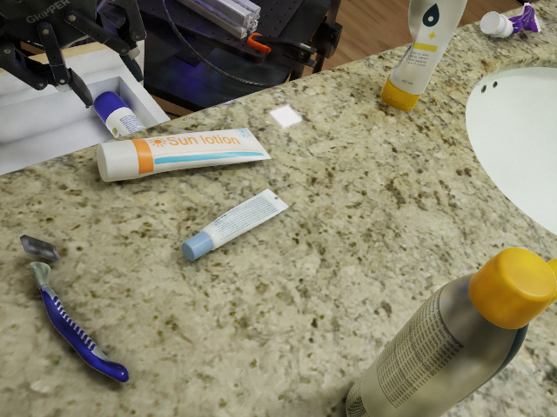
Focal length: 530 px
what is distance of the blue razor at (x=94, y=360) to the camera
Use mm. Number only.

355

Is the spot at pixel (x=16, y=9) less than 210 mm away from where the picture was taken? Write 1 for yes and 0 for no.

0

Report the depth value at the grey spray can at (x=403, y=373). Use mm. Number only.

304

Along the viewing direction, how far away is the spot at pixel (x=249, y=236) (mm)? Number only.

465

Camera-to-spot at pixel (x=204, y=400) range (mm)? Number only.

369

